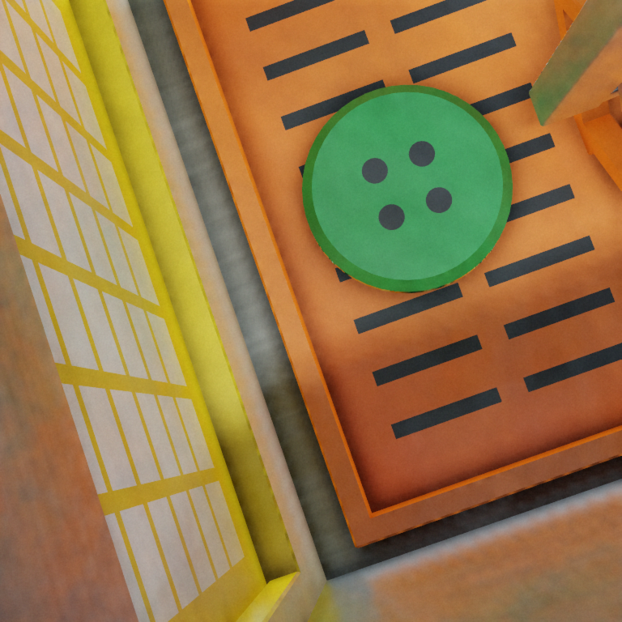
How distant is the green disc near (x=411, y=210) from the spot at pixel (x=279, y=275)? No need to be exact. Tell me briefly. Best guess: 2 centimetres.
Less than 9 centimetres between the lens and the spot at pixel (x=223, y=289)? Nope
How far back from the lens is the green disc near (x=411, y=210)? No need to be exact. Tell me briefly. That's 17 centimetres.
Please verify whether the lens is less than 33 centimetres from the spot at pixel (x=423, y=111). Yep
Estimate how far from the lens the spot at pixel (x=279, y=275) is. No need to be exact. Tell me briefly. Around 17 centimetres.
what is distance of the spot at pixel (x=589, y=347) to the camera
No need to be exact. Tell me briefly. About 17 centimetres.
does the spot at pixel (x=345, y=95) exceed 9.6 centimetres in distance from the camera Yep
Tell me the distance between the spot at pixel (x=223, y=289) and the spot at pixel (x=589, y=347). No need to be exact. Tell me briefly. The distance is about 5 centimetres.
